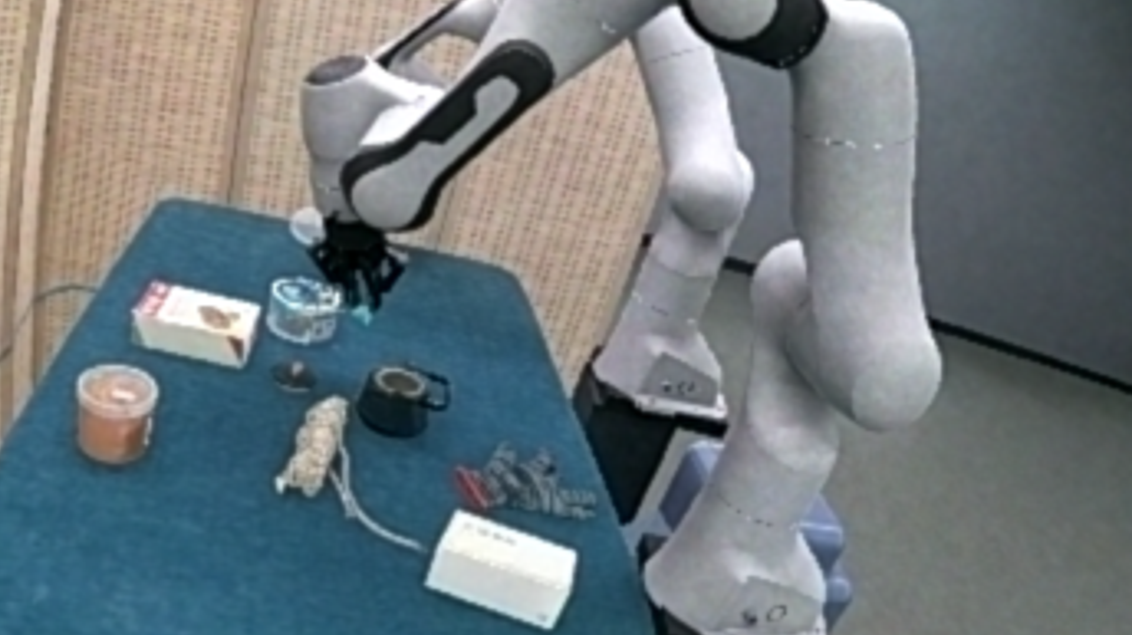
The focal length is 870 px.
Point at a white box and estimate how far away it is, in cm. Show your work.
Location: (475, 567)
Edges: (437, 546), (568, 593)
Span in pixels = sqrt((568 - 437)**2 + (593 - 546)**2) = 139 px
Real span ~ 13.3 cm
Distance from the camera = focal length * real span / span in pixels = 870 * 13.3 / 139 = 83.2 cm
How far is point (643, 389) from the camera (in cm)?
127.9
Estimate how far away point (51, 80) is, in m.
1.720
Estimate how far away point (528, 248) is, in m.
2.160
